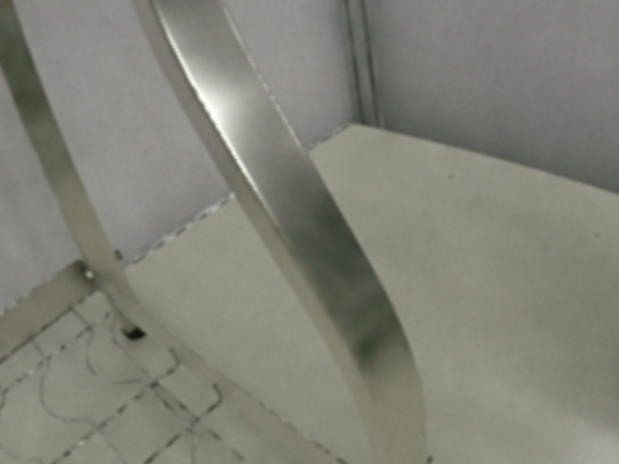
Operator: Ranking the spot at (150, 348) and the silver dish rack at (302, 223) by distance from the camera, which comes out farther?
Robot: spot at (150, 348)
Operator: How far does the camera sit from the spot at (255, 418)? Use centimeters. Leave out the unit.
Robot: 24
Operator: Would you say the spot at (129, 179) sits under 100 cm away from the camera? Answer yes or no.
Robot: Yes.
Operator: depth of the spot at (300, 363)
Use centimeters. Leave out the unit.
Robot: 34
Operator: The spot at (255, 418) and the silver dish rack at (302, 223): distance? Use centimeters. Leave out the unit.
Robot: 14
